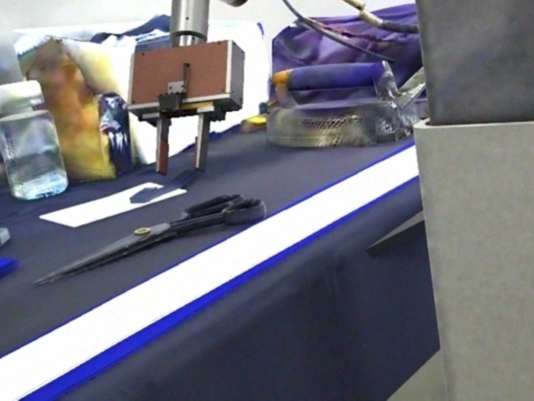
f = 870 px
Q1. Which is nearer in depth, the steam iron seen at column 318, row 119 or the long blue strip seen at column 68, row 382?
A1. The long blue strip.

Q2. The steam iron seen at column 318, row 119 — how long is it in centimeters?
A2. Roughly 21.5 cm.

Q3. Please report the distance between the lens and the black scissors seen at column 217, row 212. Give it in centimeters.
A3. Roughly 89.0 cm.

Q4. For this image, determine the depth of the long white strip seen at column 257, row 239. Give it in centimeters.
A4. Roughly 78.3 cm.

